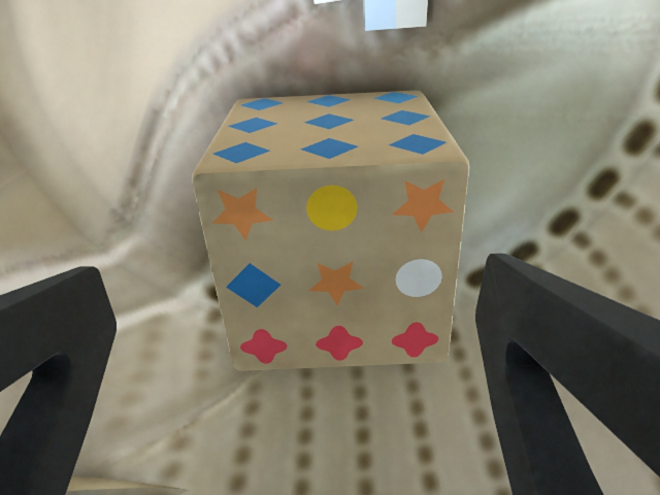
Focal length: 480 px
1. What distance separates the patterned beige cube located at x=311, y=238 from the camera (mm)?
Around 101 millimeters.
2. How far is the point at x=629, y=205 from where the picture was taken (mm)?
Around 144 millimeters.
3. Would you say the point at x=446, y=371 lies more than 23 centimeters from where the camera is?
Nope.
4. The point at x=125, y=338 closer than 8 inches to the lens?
Yep.
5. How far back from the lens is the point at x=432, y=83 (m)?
Around 0.138 meters.
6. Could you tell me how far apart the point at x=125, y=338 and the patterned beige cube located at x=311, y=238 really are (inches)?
Around 3.3 inches.
